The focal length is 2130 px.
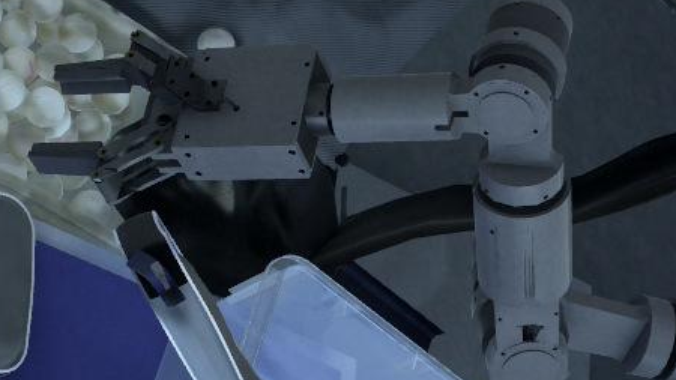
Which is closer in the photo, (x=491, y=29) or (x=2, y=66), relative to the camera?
(x=491, y=29)

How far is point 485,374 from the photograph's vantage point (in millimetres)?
3517

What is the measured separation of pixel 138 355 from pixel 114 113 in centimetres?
24.8

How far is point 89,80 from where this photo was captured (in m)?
1.583

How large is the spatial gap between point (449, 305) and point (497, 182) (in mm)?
1994

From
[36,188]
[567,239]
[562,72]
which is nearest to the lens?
[562,72]

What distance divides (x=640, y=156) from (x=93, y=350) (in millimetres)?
542

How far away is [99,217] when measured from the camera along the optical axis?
6.811 ft

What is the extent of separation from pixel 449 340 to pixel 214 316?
1.893m

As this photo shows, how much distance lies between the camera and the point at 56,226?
2.038 m

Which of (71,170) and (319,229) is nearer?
(71,170)

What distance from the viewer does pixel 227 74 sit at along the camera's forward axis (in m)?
1.523

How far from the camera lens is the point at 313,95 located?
149.1cm

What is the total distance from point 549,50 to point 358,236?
763 millimetres

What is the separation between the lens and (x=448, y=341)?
3.479m

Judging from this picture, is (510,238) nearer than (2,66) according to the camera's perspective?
Yes

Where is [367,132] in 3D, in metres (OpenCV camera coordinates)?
(0.020, -0.040, 1.478)

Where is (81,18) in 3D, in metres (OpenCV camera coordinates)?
(-0.255, -0.170, 2.111)

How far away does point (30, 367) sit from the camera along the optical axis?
1944 mm

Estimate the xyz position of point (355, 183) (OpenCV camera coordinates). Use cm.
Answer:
(2.8, -1.0, 344.0)

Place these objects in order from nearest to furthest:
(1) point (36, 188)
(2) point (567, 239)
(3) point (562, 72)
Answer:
(3) point (562, 72)
(2) point (567, 239)
(1) point (36, 188)

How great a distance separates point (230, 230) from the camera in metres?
2.158

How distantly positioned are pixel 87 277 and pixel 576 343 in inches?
20.29
